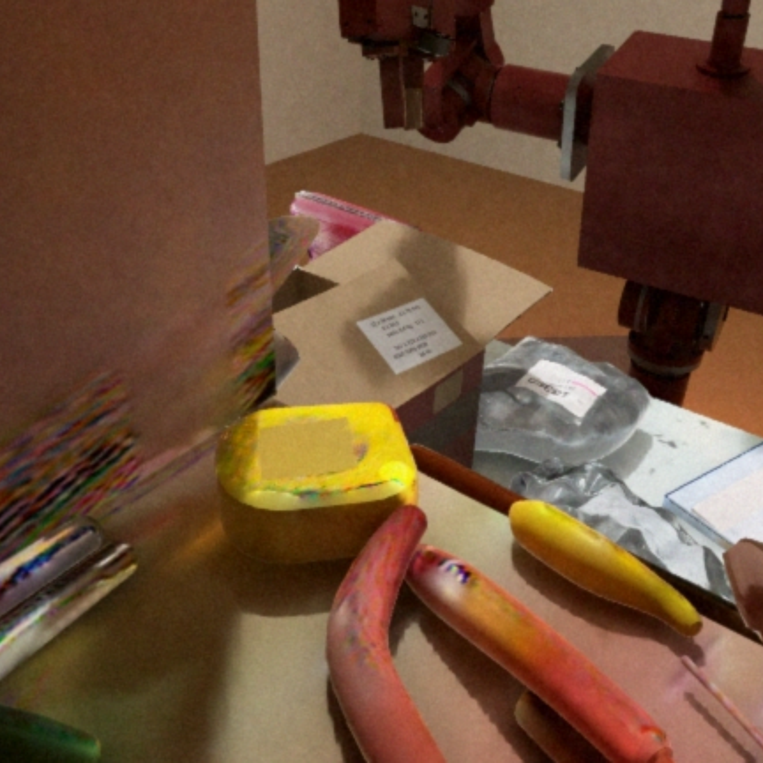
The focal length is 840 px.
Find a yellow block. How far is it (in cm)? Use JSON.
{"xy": [320, 458], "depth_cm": 32.4}
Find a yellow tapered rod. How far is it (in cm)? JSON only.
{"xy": [583, 550], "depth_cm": 30.7}
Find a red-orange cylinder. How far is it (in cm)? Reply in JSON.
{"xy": [553, 668], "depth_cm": 25.0}
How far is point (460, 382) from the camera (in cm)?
86.2
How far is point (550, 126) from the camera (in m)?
1.19
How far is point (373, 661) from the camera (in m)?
0.26
